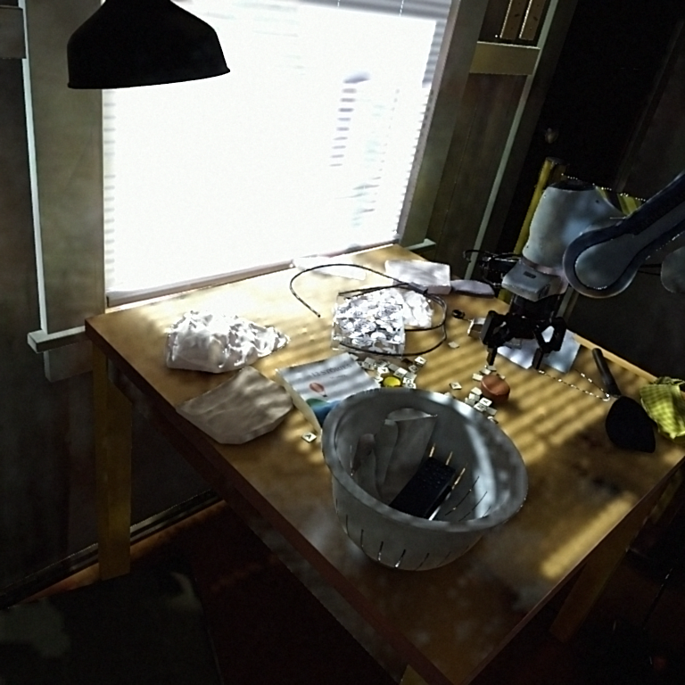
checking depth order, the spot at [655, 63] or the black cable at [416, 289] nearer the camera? the black cable at [416, 289]
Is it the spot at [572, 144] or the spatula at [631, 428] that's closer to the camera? the spatula at [631, 428]
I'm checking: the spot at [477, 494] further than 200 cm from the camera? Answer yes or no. no
